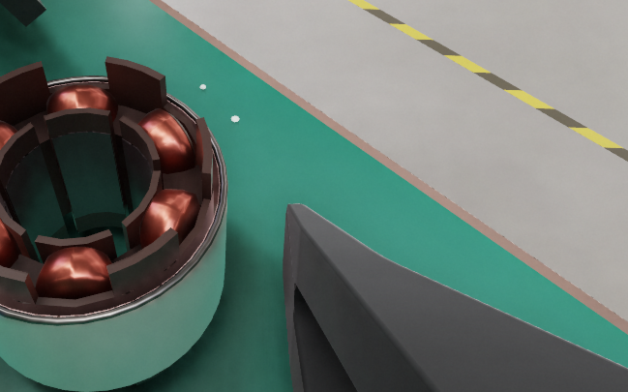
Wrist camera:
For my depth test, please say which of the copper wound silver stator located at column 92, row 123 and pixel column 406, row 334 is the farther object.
the copper wound silver stator located at column 92, row 123
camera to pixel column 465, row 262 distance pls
142 mm
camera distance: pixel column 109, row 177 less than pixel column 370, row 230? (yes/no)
yes
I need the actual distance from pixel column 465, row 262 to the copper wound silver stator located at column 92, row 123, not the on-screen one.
78 mm
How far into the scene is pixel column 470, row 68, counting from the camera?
1243 mm
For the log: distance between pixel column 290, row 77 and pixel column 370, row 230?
1061 mm
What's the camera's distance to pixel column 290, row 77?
1182 mm
